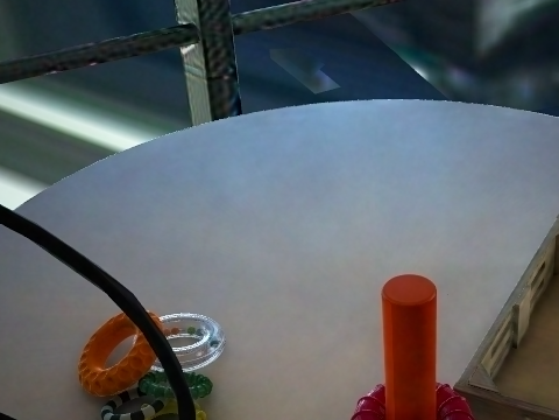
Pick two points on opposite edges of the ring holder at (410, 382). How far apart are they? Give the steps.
True size ~ 3.8 cm
Opposite edges: (383, 347), (436, 347)
Size in pixels = 436 - 383 = 53 px
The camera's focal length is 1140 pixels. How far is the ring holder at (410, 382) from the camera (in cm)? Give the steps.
Depth = focal length * true size / size in pixels = 1140 * 3.8 / 53 = 81.7 cm
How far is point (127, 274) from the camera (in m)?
1.16
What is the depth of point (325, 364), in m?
1.03
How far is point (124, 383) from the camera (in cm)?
97.4
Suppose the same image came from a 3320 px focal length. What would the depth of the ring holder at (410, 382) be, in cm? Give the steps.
Depth = focal length * true size / size in pixels = 3320 * 3.8 / 53 = 238.0 cm
